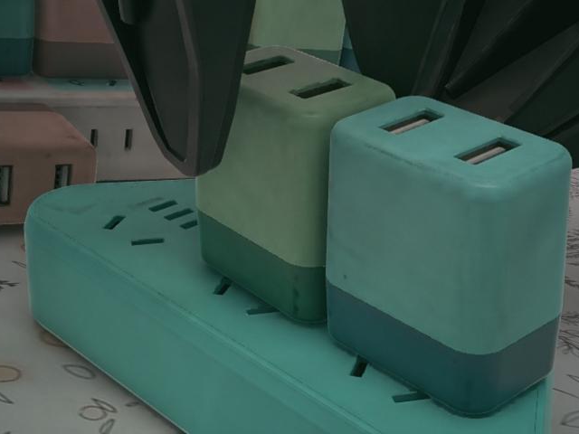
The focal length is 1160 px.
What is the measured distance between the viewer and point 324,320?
0.770 feet

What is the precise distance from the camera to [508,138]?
20.3 cm

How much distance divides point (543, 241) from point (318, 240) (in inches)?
1.82

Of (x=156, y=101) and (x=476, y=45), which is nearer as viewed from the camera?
(x=156, y=101)

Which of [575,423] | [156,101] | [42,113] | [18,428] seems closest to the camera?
[156,101]

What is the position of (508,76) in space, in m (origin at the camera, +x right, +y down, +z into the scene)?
(0.051, -0.033, 0.270)

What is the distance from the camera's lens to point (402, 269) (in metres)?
0.20

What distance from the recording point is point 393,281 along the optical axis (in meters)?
0.21

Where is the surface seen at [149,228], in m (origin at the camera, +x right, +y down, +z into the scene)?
(-0.033, 0.003, 0.276)

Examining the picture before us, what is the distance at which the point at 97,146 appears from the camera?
0.40 m

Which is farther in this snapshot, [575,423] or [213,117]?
[575,423]

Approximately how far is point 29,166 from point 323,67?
0.444 feet

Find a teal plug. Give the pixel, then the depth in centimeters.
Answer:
[488,261], 19.2 centimeters

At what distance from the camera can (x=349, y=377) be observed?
21.9 cm

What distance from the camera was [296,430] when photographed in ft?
0.71

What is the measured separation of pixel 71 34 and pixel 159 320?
19.0 centimetres

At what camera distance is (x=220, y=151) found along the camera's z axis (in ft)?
0.70

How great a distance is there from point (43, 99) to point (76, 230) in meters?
0.13
